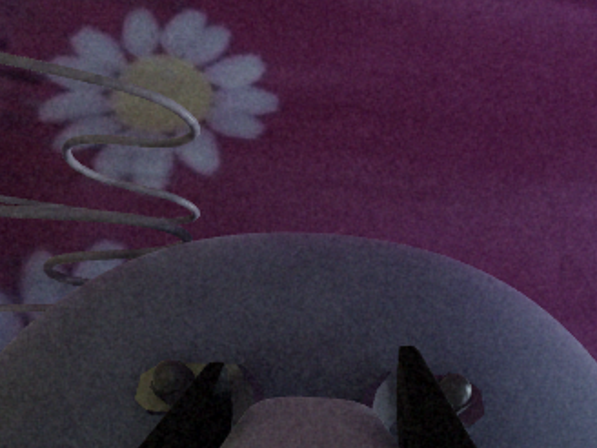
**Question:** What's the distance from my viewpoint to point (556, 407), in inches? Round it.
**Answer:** 8 in

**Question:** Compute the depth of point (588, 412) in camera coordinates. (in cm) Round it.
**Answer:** 20 cm

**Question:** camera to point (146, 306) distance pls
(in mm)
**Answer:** 210 mm

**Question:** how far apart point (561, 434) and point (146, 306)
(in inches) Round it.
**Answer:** 5 in

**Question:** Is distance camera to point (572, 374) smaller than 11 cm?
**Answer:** No

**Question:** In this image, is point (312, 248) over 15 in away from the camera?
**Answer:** No

